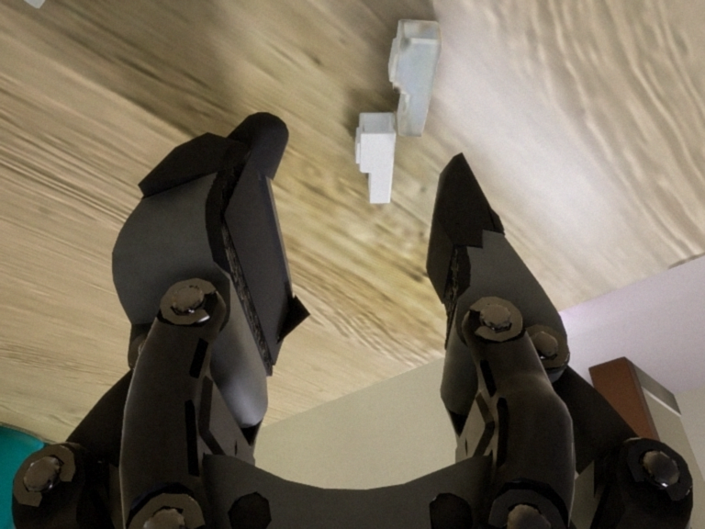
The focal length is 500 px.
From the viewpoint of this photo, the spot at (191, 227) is 3 inches away.
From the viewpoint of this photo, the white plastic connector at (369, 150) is 5 inches away.
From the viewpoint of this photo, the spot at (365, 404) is 30 inches away.
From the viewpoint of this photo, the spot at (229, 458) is 3 inches away.
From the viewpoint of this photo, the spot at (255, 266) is 4 inches away.
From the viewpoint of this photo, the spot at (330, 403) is 28 inches away.
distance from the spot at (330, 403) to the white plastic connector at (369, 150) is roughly 25 inches
